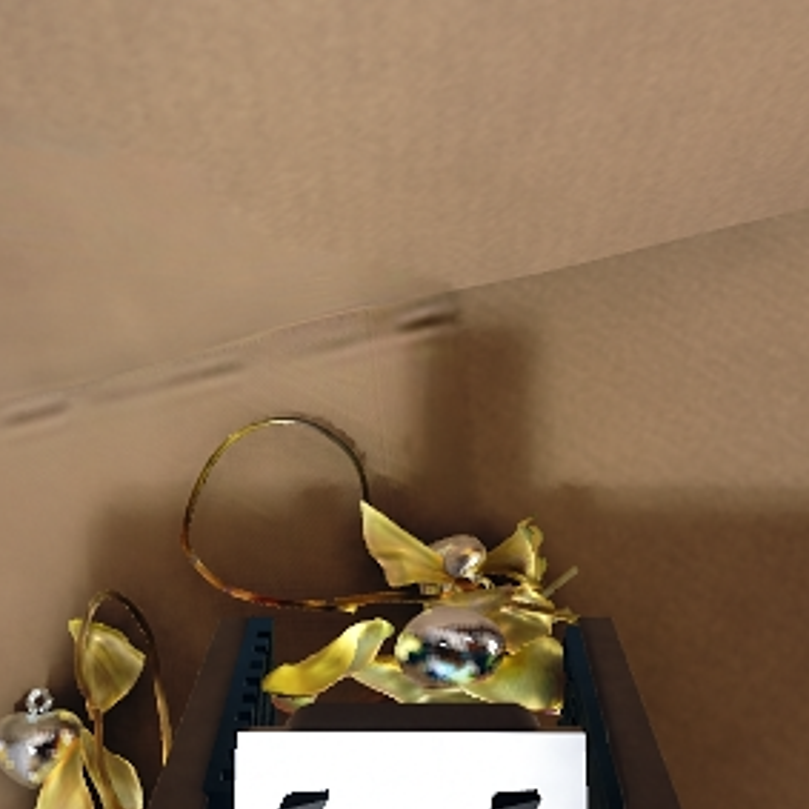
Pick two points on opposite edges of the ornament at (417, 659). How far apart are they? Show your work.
Real size ~ 4.2 cm
Endpoints: (306, 658), (562, 661)
Size in pixels = sqrt((562 - 306)**2 + (661 - 658)**2) = 256 px
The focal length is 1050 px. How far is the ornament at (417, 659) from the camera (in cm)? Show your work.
Depth = focal length * real size / size in pixels = 1050 * 4.2 / 256 = 17.2 cm
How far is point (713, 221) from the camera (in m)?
0.29
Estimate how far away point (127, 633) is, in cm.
23.2
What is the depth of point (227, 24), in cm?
19.1
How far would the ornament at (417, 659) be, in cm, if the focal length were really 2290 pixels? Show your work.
Depth = focal length * real size / size in pixels = 2290 * 4.2 / 256 = 37.6 cm
